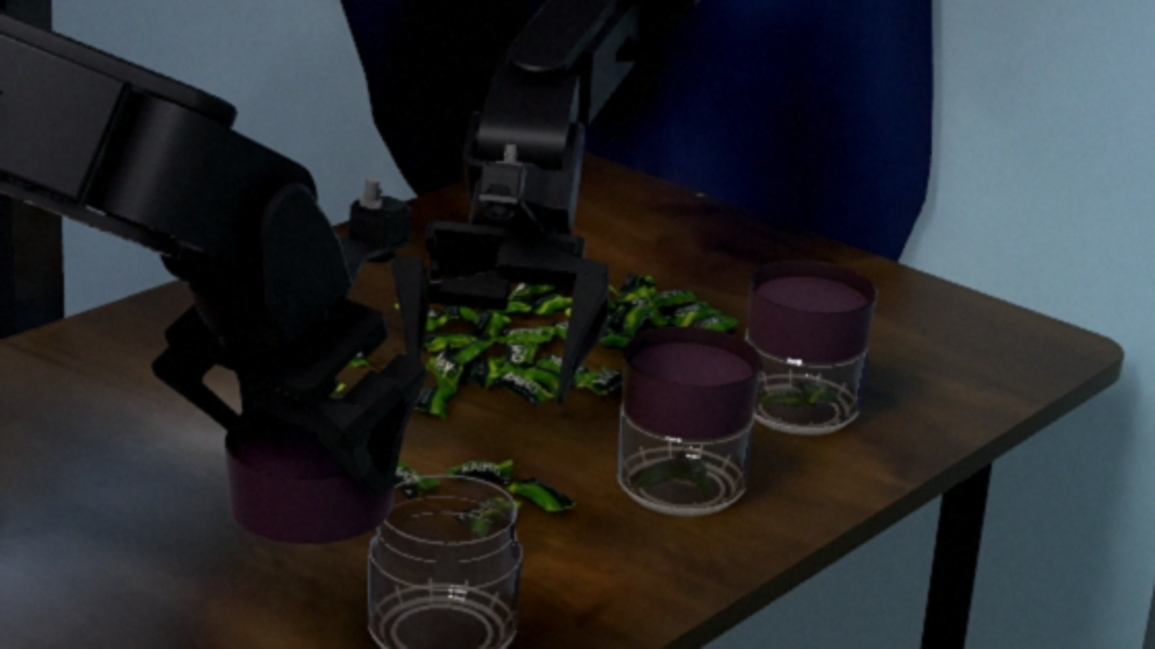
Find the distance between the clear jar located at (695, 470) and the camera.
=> about 4.9 feet
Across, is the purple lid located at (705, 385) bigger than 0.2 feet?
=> yes
